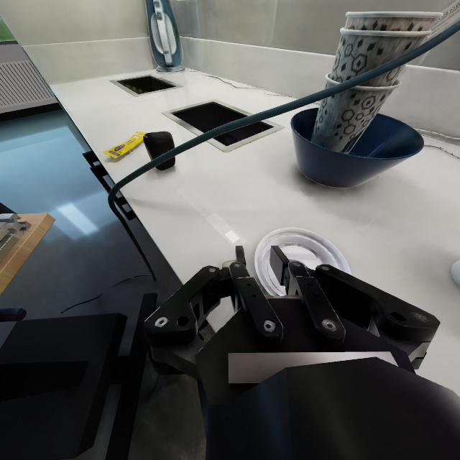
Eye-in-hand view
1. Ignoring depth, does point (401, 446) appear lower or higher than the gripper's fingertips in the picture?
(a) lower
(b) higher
a
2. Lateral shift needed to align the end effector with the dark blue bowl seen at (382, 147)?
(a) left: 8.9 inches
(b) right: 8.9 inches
b
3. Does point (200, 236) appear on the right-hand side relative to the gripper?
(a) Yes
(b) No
b
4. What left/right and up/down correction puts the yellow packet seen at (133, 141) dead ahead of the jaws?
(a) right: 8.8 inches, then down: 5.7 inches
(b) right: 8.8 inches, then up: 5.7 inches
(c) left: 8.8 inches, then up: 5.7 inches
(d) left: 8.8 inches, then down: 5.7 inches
c
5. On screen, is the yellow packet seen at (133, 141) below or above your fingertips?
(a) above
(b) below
a
